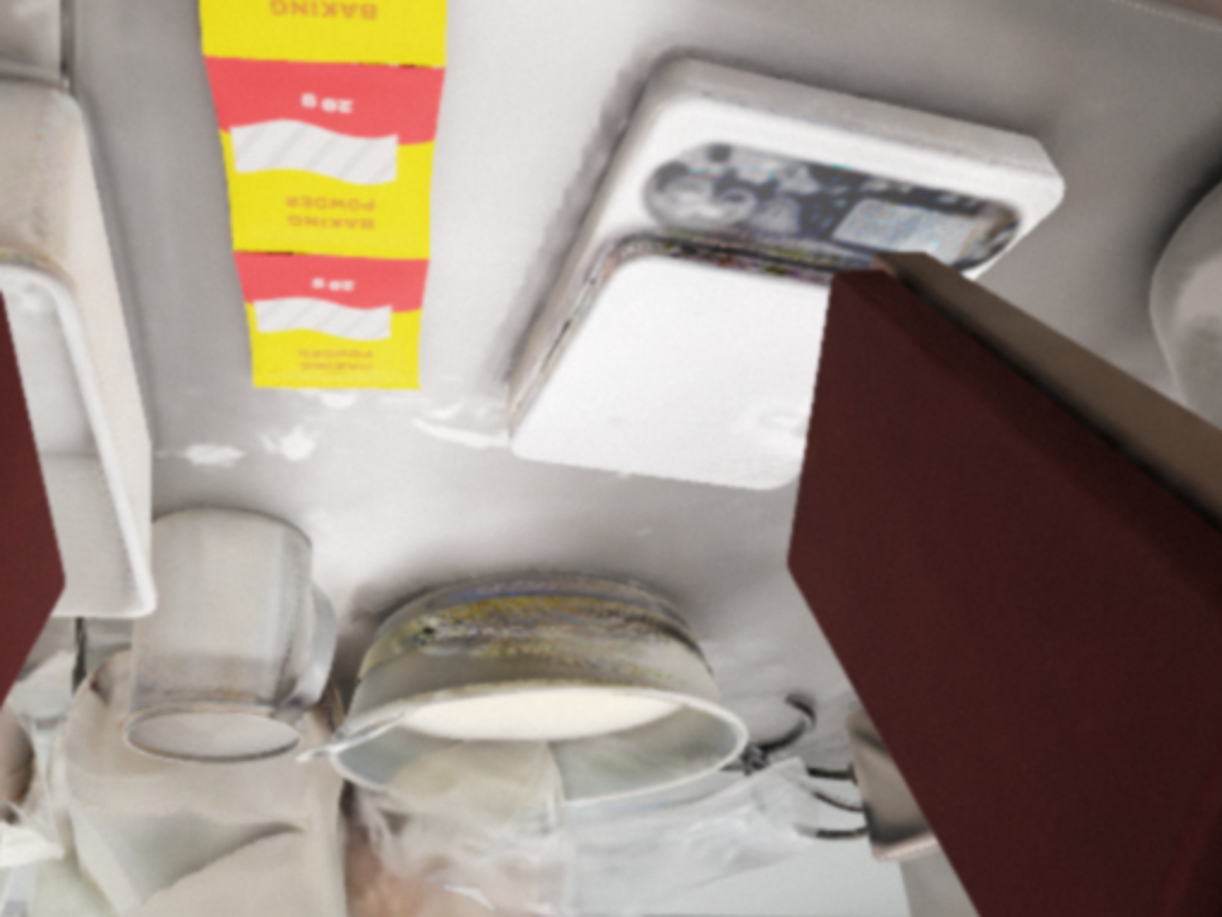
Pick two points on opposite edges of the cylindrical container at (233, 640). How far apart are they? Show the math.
Real size ≈ 13.2 cm
Edge pixels: (218, 763), (250, 509)
Apparent size = √((250 − 218)² + (763 − 509)²) = 256 px
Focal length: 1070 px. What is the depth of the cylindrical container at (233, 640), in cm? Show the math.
Depth = focal length × real size ÷ apparent size = 1070 × 13.2 ÷ 256 = 55.2 cm
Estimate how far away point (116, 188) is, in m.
0.339
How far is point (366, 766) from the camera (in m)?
0.676
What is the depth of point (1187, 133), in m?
0.329
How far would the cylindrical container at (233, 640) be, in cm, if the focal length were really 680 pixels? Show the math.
Depth = focal length × real size ÷ apparent size = 680 × 13.2 ÷ 256 = 35.1 cm
